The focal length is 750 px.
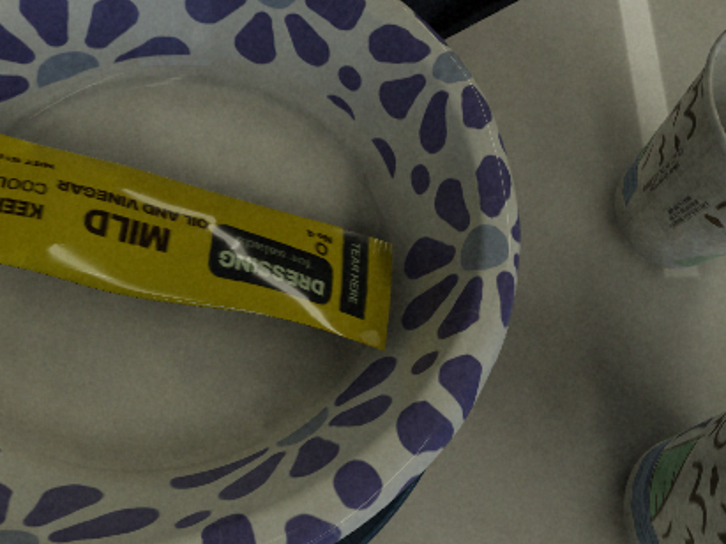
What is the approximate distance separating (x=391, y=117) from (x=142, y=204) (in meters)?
0.063

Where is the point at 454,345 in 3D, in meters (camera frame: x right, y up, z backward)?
(0.021, -0.015, -0.169)

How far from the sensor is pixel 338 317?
7.36 inches

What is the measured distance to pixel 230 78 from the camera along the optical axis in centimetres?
21.6

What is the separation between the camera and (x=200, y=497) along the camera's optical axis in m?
0.169

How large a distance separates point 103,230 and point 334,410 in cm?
6.2

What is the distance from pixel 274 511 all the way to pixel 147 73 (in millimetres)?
118

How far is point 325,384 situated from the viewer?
196 mm

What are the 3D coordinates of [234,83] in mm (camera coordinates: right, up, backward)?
(-33, 52, -216)

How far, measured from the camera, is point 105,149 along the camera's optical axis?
207mm

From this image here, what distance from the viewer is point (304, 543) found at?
0.155 m

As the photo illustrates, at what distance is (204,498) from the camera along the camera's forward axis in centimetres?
16.7

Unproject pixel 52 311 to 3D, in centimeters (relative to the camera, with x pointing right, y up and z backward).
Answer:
(-6.5, -0.6, -19.5)

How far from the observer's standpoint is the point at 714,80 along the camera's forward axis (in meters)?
0.298

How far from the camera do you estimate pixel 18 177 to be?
0.174m
